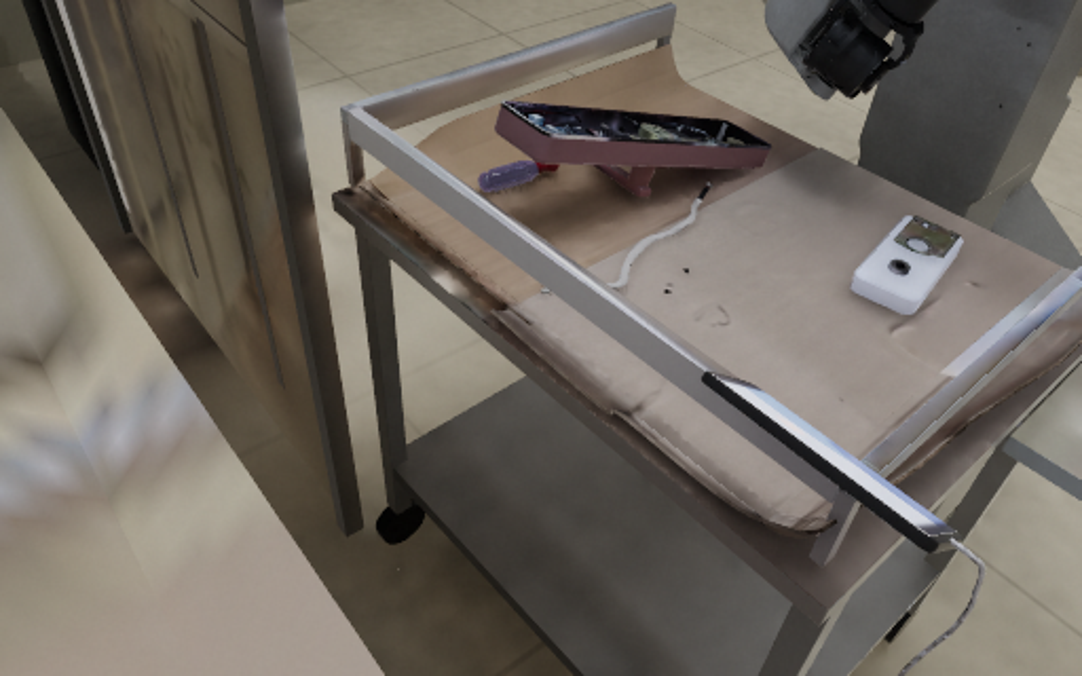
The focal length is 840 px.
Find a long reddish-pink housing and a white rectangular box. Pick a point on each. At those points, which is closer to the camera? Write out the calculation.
Long reddish-pink housing: at (664, 132), depth ≈ 91.4 cm
White rectangular box: at (878, 284), depth ≈ 80.4 cm
Comparison: 80.4 < 91.4
Closer to the camera: white rectangular box
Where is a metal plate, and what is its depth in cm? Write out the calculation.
Location: (937, 248)
Opposite edges: (903, 228), (950, 249)
Size in the image = √((950 − 903)² + (249 − 228)²) = 51 px
Real size ≈ 5.0 cm
Distance from the camera = focal length × real size / size in the image = 840 × 5.0 / 51 = 82.4 cm
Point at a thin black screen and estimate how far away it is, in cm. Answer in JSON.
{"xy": [865, 489], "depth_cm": 46.3}
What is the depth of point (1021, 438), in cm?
73.8
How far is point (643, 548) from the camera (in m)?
1.157
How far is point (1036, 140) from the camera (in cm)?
110.3
